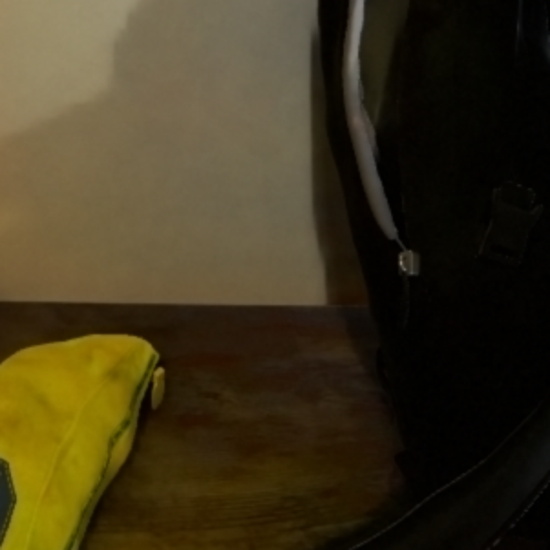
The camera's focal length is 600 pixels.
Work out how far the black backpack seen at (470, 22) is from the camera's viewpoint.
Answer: 27.6 centimeters
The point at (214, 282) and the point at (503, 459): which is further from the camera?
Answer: the point at (214, 282)
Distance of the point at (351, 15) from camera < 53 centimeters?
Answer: yes
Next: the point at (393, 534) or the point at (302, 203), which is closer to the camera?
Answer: the point at (393, 534)
